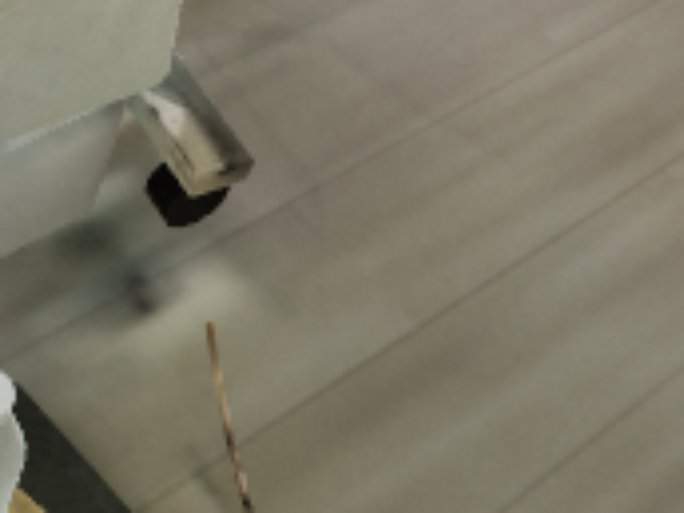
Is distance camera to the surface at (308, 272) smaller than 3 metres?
Yes
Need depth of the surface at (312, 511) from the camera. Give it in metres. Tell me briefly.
1.4 metres or so.
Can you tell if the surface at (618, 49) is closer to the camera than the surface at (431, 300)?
No
